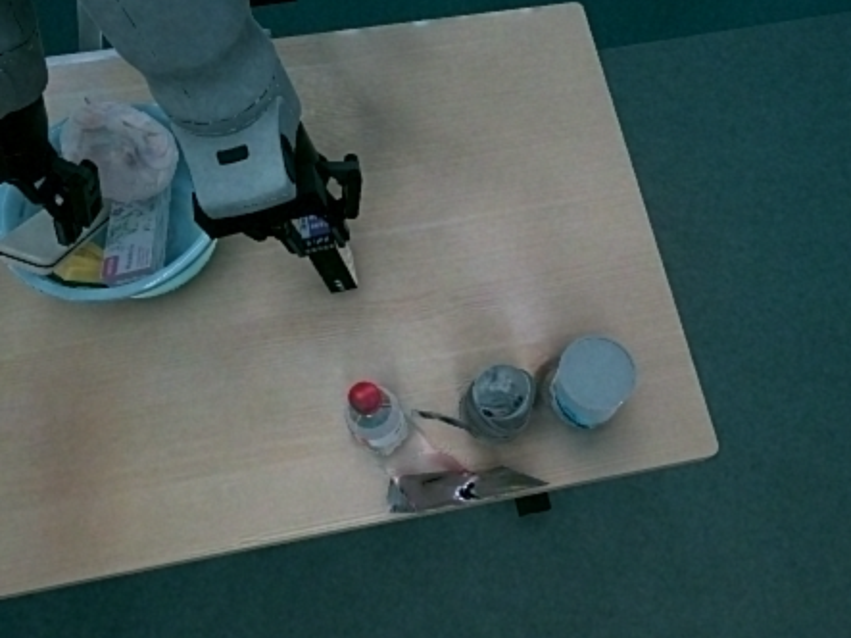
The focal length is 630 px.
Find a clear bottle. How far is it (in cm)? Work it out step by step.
Location: (371, 429)
Edge pixels: (353, 436), (401, 410)
Apparent size = √((401 − 353)² + (436 − 410)²) = 55 px
Physical size ≈ 5.0 cm
Distance from the camera = focal length × physical size / apparent size = 630 × 5.0 / 55 = 57.3 cm
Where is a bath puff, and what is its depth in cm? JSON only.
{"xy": [110, 135], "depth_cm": 61.7}
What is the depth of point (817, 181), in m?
1.664
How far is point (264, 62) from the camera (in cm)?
41.4
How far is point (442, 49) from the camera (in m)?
0.810
